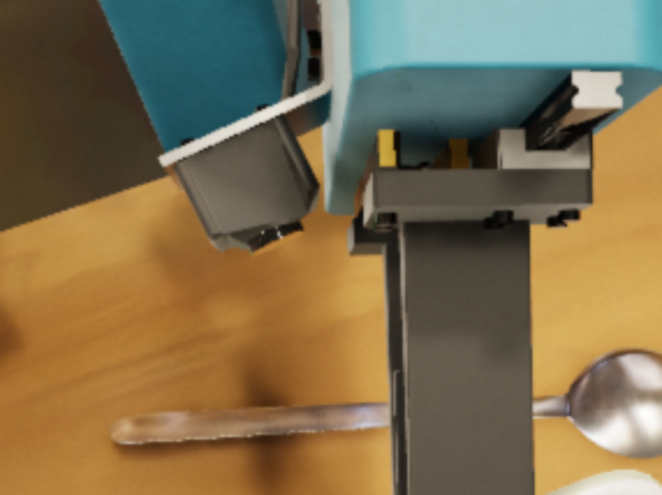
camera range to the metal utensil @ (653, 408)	0.489 meters
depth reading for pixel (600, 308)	0.561 meters
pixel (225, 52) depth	0.863 meters
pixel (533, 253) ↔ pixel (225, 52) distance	0.383 meters
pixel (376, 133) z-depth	0.170 meters
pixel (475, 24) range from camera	0.133 meters
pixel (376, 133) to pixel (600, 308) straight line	0.423 meters
